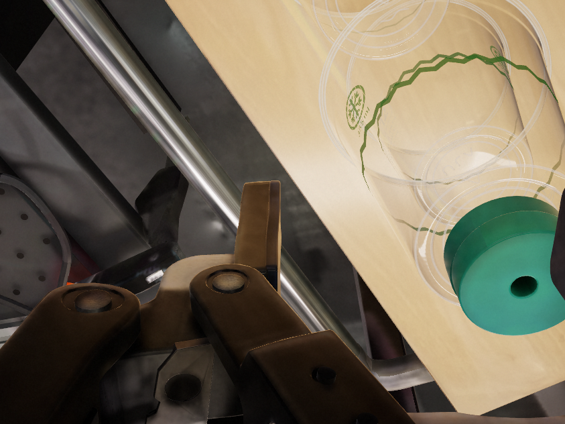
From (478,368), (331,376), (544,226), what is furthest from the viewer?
(478,368)

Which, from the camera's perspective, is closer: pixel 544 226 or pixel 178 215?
pixel 544 226

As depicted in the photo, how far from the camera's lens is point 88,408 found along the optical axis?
9.5 cm

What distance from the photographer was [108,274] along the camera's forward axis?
1.926ft

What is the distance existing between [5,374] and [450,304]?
18.40 inches

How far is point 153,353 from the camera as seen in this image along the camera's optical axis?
0.347ft

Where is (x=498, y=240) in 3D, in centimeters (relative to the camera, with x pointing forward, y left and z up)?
(20.6, -5.7, -0.8)

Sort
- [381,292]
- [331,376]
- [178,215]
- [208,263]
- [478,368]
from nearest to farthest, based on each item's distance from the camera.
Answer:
[331,376], [208,263], [381,292], [478,368], [178,215]

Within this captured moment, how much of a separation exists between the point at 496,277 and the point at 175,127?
0.302 meters

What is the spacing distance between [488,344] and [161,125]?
0.278m

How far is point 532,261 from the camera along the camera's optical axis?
209 mm

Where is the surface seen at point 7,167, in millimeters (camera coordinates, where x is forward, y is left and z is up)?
(566, 200, 32)

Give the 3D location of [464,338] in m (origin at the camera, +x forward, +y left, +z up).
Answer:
(0.550, -0.129, -0.090)

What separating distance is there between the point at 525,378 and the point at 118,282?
31.0 centimetres

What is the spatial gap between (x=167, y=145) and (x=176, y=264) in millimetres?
363

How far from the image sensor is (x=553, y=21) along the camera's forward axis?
0.422 m

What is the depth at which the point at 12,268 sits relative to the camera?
59.8 centimetres

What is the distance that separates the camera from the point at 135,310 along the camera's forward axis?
10.4cm

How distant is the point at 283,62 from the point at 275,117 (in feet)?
0.112

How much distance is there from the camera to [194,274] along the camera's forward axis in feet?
0.408

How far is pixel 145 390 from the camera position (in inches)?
4.24

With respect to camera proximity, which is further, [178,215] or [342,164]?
[178,215]

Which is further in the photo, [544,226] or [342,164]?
[342,164]
